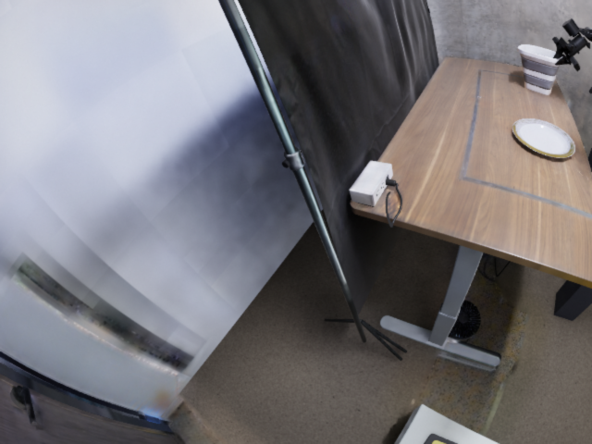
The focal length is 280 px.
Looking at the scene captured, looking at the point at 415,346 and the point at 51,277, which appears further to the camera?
the point at 415,346

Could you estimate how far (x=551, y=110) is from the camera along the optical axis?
748 mm

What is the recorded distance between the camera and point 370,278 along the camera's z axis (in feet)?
3.387

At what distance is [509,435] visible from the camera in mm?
694

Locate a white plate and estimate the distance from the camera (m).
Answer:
(548,135), 0.664 m

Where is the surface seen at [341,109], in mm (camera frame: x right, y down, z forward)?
(104, -256, 586)

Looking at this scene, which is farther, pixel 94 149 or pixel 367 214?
pixel 94 149

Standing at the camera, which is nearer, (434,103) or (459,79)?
(434,103)

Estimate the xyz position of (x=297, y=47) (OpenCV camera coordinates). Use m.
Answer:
(0.002, -0.303, 0.413)

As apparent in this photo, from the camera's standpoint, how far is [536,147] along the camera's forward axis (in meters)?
0.651

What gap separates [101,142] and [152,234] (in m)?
0.435

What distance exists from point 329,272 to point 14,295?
1616mm

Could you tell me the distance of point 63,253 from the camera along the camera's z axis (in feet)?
2.457

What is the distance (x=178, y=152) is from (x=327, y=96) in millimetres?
762

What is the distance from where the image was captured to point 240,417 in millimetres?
1169

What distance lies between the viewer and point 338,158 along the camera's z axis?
64.0 cm

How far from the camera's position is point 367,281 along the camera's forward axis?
1.014 m

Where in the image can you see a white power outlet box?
(378,180)

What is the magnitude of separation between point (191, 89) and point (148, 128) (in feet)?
0.828
